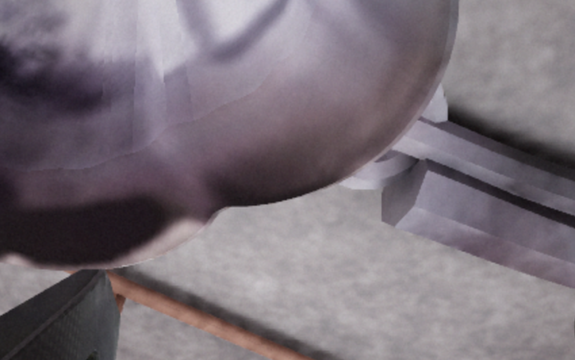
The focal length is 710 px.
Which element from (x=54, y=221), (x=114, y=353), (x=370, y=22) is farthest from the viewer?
(x=54, y=221)

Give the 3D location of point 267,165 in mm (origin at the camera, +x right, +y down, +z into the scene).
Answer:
(-5, -3, 167)

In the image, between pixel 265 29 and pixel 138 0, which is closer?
pixel 265 29

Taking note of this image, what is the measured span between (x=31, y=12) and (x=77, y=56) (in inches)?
0.81

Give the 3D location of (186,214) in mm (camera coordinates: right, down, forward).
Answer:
(-25, 9, 177)

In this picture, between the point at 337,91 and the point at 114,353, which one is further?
the point at 337,91

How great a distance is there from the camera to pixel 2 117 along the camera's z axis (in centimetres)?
18.5

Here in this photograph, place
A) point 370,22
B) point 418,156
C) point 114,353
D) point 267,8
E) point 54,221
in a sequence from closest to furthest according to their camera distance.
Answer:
1. point 114,353
2. point 370,22
3. point 267,8
4. point 54,221
5. point 418,156

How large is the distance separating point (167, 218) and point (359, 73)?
63 millimetres

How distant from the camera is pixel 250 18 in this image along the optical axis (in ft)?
0.543

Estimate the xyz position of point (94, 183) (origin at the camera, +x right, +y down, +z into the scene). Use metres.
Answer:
(-0.049, 0.001, 0.181)

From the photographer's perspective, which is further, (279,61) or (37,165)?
(37,165)

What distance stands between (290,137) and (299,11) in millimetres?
28

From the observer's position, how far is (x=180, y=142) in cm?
17.0

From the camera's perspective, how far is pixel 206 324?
323 millimetres

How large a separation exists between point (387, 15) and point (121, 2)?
0.088 metres

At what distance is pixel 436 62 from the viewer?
0.464 ft

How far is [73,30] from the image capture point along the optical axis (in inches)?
7.71

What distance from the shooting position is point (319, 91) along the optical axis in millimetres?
155

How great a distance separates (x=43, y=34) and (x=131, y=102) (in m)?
0.037

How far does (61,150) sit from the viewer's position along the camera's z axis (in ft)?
0.598

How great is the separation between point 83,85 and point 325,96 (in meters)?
0.072

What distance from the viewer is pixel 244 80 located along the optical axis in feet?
0.538
